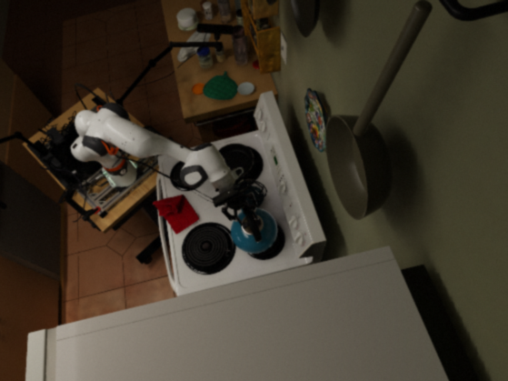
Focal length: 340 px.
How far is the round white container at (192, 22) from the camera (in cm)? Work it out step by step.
Real span ~ 14.1 cm
Edges: (185, 8), (189, 30)
Apparent span = sqrt((189 - 185)**2 + (30 - 8)**2) = 22 px
Depth = focal length * real span / apparent span = 340 * 14.1 / 22 = 217.9 cm
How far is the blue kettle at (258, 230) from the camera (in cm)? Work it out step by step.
Real span ~ 19.7 cm
Edges: (230, 230), (277, 230)
Apparent span = 277 - 230 = 47 px
Depth = focal length * real span / apparent span = 340 * 19.7 / 47 = 142.5 cm
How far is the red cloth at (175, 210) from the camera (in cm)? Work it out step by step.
Real span ~ 13.4 cm
Edges: (165, 218), (189, 202)
Apparent span = sqrt((189 - 165)**2 + (218 - 202)**2) = 29 px
Depth = focal length * real span / apparent span = 340 * 13.4 / 29 = 157.1 cm
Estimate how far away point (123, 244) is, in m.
2.63
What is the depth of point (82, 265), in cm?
260.3
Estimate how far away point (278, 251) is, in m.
1.49
